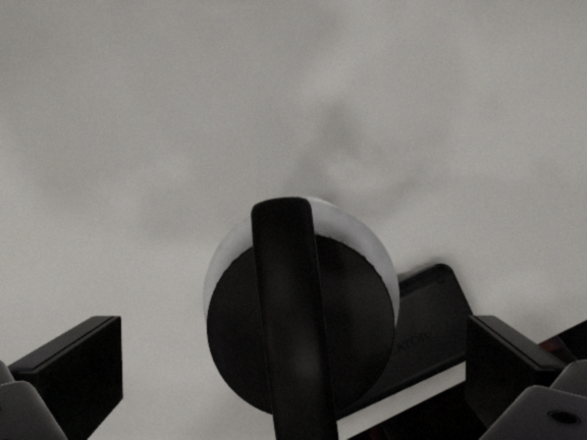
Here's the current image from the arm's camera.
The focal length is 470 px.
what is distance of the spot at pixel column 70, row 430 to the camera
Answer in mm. Depth: 91 mm.
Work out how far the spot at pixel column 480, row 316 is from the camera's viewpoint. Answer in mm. About 110 mm from the camera.
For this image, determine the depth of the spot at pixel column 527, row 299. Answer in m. Close to 0.405 m.
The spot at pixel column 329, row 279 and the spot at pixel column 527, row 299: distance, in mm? Best guess: 311 mm.
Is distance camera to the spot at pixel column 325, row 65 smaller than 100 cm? Yes
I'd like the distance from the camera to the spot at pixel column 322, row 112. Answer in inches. About 15.7 in from the camera.
